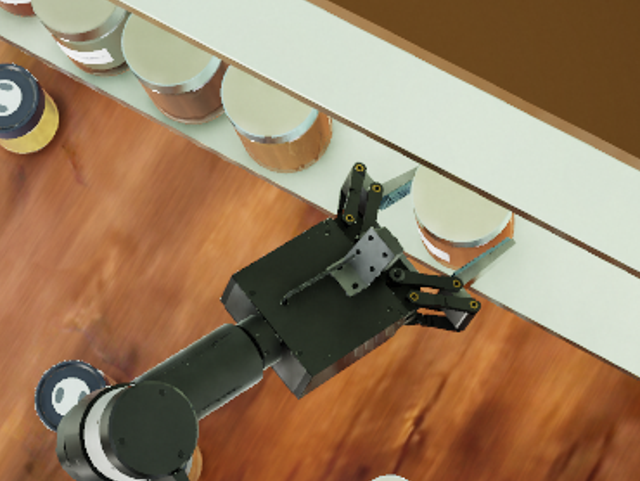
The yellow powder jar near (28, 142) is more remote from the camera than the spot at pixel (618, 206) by 1.06m.
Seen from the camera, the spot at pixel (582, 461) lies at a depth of 2.02m.
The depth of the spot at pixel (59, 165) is 2.17m.
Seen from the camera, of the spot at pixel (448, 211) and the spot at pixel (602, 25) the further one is the spot at pixel (448, 211).
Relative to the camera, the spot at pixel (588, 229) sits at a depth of 1.07m.
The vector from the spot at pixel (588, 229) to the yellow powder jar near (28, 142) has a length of 1.19m.
